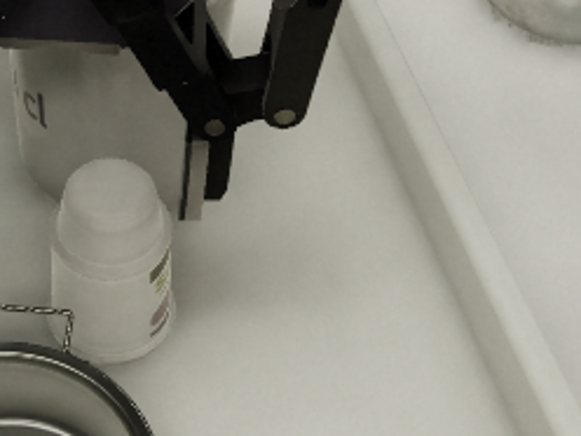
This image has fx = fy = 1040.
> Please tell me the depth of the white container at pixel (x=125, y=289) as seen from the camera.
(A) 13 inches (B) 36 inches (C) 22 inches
(A) 13 inches
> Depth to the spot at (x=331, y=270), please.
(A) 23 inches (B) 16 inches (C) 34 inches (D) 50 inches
(B) 16 inches
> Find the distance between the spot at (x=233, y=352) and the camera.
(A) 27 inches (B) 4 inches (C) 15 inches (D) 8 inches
(C) 15 inches
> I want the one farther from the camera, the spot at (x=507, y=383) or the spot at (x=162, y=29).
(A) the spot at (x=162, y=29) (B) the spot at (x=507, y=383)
(B) the spot at (x=507, y=383)
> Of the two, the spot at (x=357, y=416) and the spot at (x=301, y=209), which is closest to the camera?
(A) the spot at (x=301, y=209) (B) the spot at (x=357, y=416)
(B) the spot at (x=357, y=416)
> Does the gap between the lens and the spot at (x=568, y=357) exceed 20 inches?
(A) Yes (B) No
(B) No
